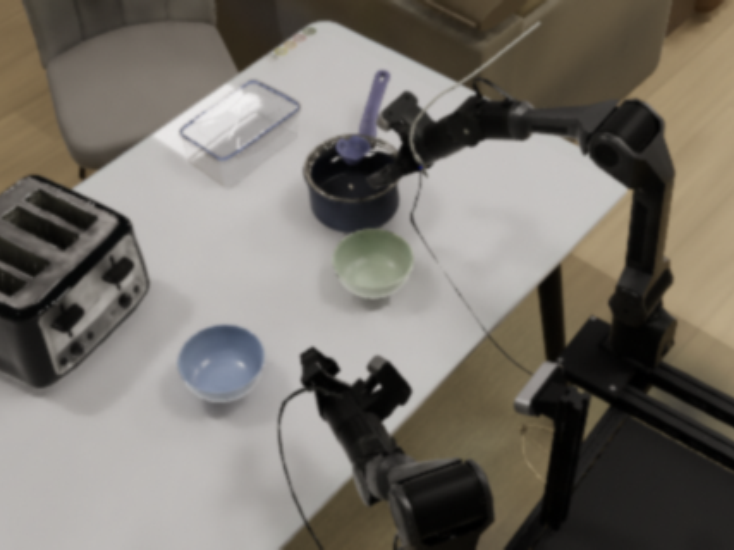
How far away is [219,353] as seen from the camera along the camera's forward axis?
6.093 feet

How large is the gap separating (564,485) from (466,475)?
0.445 metres

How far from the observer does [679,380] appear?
73.45 inches

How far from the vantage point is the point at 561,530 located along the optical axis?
5.638ft

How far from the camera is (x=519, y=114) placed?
66.10 inches

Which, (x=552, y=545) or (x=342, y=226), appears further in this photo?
(x=342, y=226)

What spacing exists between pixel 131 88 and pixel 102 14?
261 millimetres

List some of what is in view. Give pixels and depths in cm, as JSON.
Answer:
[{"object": "dark blue saucepan", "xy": [330, 210], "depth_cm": 200.2}, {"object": "clear rectangular kitchenware", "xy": [253, 128], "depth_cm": 211.1}, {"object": "blue bowl", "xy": [220, 373], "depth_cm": 184.1}, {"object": "green bowl", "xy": [368, 256], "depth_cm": 198.5}]

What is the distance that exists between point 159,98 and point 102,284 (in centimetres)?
97.9

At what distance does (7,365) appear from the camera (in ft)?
5.955

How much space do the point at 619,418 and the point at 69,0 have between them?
1.682 metres

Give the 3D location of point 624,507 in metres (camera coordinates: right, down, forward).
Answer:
(0.377, 0.341, 1.740)

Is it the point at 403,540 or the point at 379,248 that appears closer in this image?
the point at 403,540

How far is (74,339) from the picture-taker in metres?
1.821

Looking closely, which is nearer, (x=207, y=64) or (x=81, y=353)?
(x=81, y=353)

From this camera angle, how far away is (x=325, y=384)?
61.25 inches

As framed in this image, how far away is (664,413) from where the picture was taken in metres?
1.825

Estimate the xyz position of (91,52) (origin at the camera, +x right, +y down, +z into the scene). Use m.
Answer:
(-0.654, -0.529, 2.843)
